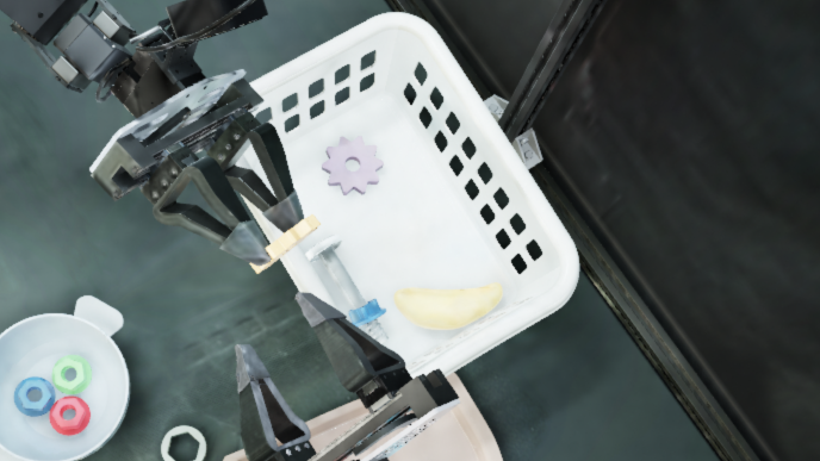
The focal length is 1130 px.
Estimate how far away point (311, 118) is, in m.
1.008
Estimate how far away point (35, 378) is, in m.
0.936
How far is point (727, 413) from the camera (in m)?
0.975
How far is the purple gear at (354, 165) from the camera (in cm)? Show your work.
Actual size ~ 5.3 cm
Opposite edges: (321, 165), (382, 165)
Size in pixels = 382 - 321 = 61 px
Depth = focal length * actual size / size in pixels = 1130 * 5.3 / 61 = 98.2 cm
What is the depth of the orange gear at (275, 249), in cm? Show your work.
Actual size ~ 5.4 cm
Opposite edges: (252, 268), (316, 218)
Size in pixels = sqrt((316 - 252)**2 + (268 - 218)**2) = 81 px
Depth = focal length * actual size / size in pixels = 1130 * 5.4 / 81 = 75.3 cm
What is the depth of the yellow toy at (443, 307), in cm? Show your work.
Actual size ~ 8.2 cm
Opposite edges: (399, 310), (496, 304)
Size in pixels = sqrt((496 - 399)**2 + (310 - 304)**2) = 97 px
Depth = focal length * actual size / size in pixels = 1130 * 8.2 / 97 = 95.5 cm
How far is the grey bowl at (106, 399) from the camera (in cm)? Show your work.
Actual size ~ 12.2 cm
Opposite edges: (24, 319), (79, 459)
Size in pixels = sqrt((79 - 24)**2 + (459 - 319)**2) = 150 px
Depth = focal length * actual size / size in pixels = 1130 * 12.2 / 150 = 91.9 cm
